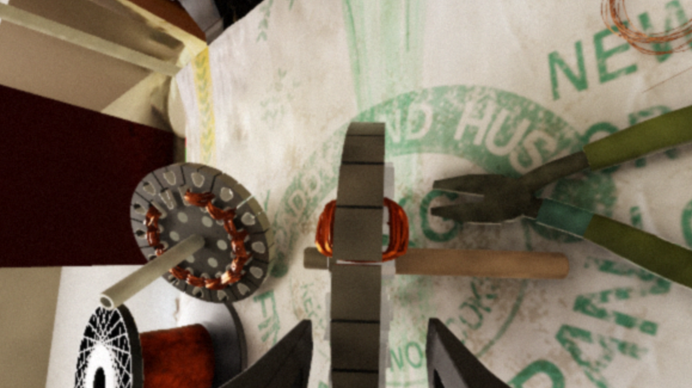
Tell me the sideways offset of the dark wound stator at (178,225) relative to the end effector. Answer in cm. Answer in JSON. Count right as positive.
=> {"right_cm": -15.8}
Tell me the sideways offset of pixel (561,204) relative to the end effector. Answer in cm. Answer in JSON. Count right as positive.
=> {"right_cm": 8.6}
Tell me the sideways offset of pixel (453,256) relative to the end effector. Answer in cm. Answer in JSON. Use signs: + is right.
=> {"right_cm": 3.6}
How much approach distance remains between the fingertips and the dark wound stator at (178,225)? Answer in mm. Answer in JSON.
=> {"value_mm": 152}
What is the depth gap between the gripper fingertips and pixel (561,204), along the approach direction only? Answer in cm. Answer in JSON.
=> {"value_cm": 5.7}
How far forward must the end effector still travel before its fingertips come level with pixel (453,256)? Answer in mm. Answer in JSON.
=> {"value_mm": 45}
